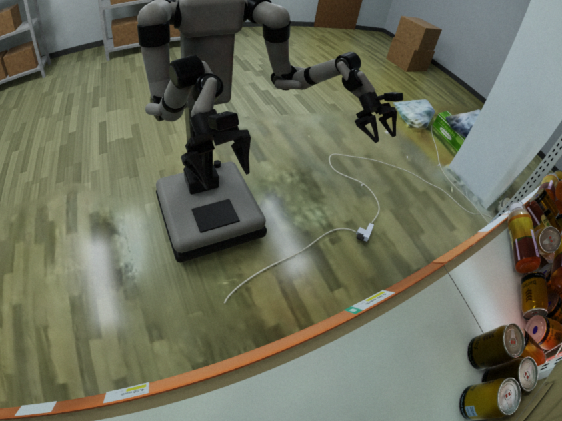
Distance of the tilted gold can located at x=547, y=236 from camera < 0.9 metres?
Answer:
Yes.
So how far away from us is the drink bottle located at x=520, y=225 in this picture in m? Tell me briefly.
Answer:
Looks like 0.57 metres.
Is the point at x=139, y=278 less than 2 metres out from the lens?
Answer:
Yes.
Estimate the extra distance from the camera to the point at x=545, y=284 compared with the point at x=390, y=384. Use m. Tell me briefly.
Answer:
Something like 0.08 metres.
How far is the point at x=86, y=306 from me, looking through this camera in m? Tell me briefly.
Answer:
About 1.21 metres from the camera.
